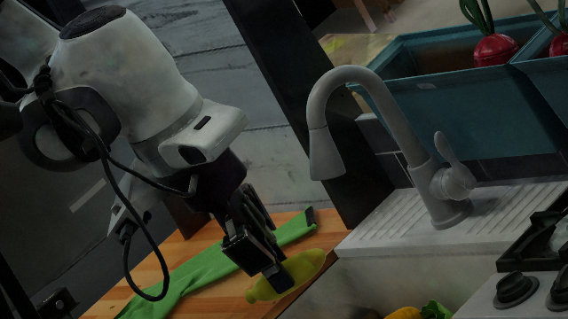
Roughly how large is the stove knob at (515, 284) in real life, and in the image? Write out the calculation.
Physical span ≈ 3.5 cm
Edge pixels: (497, 297), (527, 277)
Span in pixels = √((527 − 497)² + (297 − 277)²) = 36 px
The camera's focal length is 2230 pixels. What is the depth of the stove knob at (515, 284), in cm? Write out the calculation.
Depth = focal length × physical span / span in pixels = 2230 × 3.5 / 36 = 216.8 cm
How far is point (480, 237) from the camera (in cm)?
232.4
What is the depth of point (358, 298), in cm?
253.3
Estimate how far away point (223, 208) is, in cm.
229.1
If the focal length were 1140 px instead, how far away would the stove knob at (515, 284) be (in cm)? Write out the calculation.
Depth = focal length × physical span / span in pixels = 1140 × 3.5 / 36 = 110.8 cm
